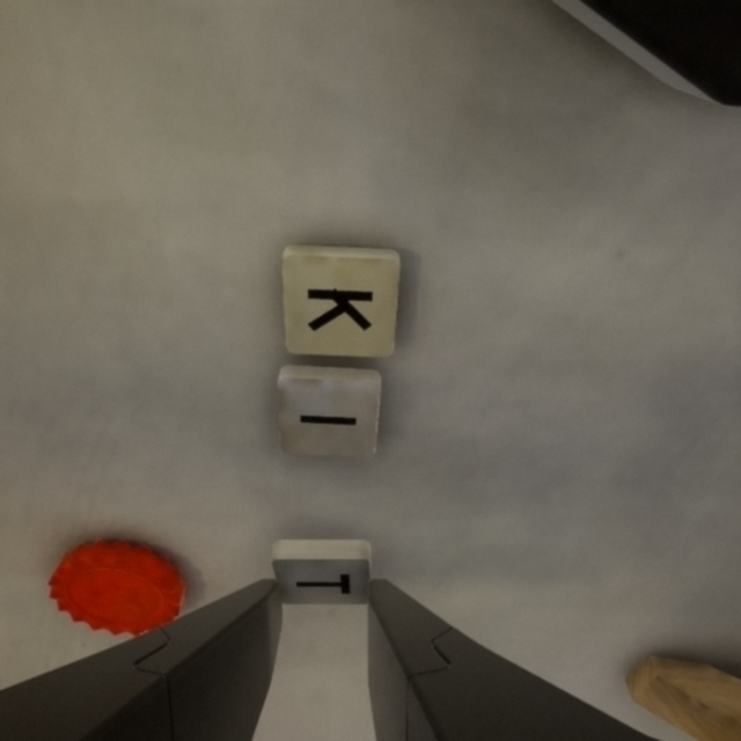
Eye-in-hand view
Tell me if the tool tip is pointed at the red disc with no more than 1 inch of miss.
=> nope
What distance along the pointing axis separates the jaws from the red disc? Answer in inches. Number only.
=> 0.8
